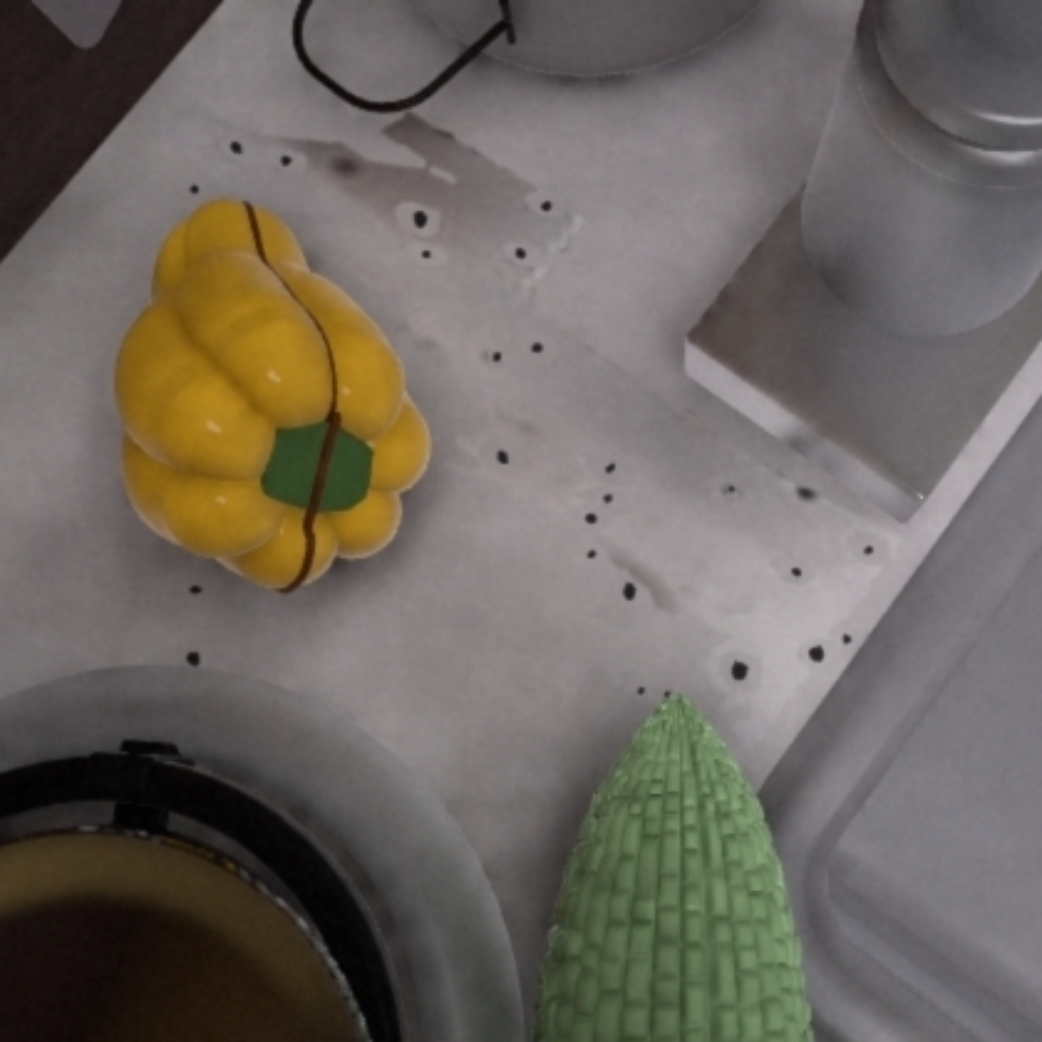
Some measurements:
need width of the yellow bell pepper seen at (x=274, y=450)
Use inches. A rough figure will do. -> Roughly 2 in.
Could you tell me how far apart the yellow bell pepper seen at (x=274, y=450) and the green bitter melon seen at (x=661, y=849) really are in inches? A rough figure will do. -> 3 in or so.
